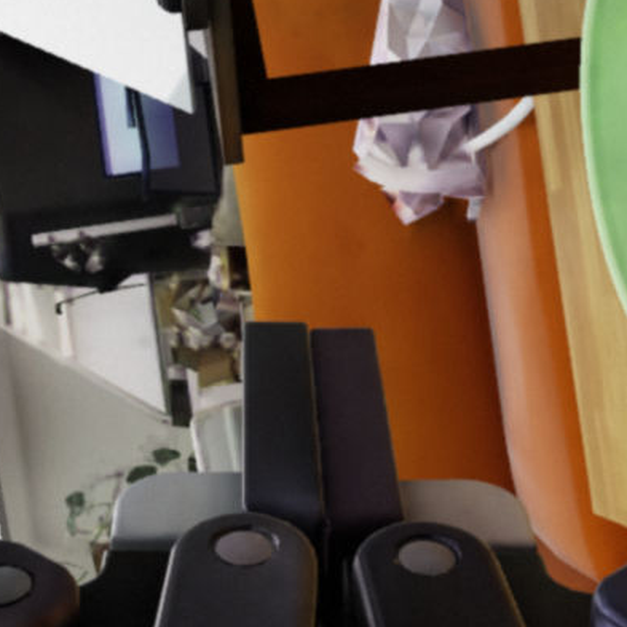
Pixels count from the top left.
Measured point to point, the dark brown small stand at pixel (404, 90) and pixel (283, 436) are 619mm apart.
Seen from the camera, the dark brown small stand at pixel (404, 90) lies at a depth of 741mm.
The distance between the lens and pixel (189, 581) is 113mm.
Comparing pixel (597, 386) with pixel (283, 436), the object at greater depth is pixel (597, 386).
